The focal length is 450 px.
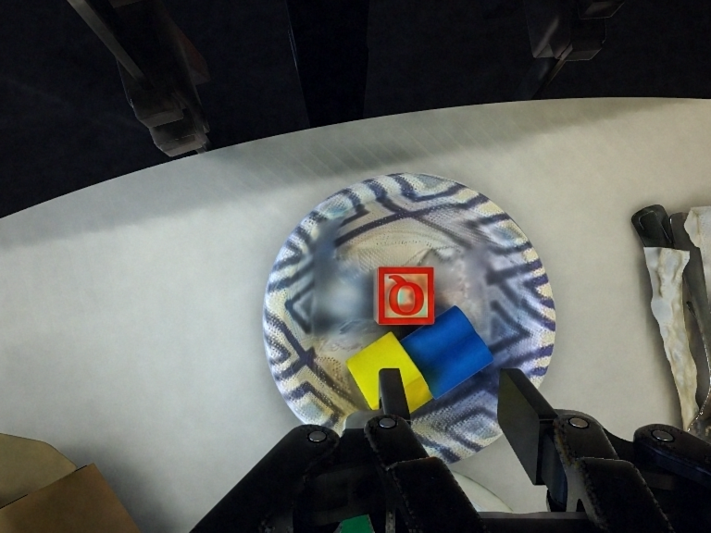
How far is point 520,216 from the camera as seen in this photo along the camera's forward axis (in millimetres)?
273

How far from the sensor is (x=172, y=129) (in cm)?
21.1

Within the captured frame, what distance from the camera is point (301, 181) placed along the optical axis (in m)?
0.271

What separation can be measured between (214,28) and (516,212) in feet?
3.311

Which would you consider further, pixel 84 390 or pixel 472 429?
pixel 84 390

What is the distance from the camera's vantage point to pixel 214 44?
3.387ft

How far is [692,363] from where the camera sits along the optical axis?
0.260 meters

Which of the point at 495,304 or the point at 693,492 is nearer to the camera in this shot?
the point at 693,492

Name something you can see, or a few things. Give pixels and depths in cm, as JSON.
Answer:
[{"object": "letter block", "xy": [391, 306], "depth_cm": 23.6}]

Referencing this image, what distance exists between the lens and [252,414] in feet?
0.860

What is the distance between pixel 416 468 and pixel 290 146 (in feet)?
0.715

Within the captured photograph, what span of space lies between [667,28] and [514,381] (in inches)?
50.59

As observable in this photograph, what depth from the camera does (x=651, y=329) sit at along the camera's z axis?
27.1 centimetres

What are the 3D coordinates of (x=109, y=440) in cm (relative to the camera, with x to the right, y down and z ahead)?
(-14.1, 9.9, 25.9)

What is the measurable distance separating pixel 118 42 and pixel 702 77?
4.317 ft

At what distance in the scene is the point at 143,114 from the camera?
7.50 inches

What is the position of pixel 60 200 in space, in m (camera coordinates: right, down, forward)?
(-0.174, -0.039, 0.267)

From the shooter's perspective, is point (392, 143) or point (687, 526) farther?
point (392, 143)
